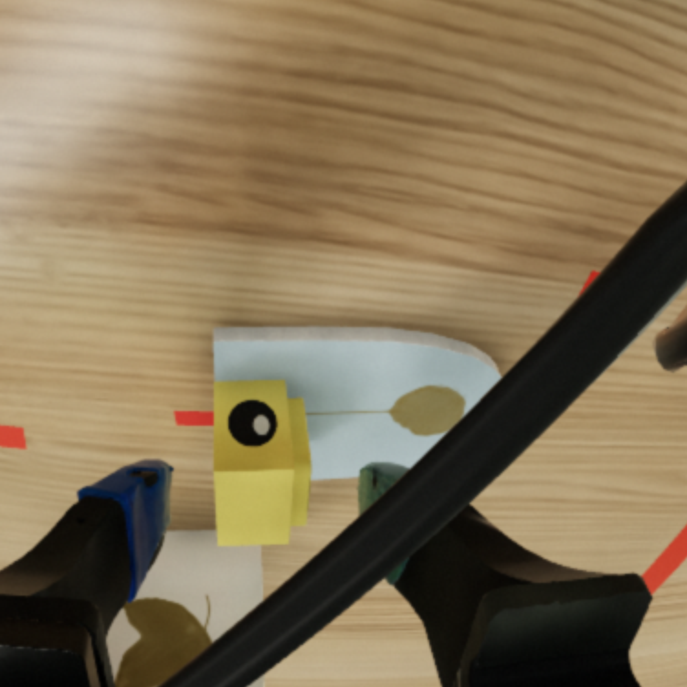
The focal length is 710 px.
camera range to the point at 103,340: 18.3 cm
est. distance the point at 150,454 to the point at 388,412: 7.4 cm
the point at 147,178 camera distance: 15.5 cm
the point at 514,103 z distance from camera: 15.5 cm
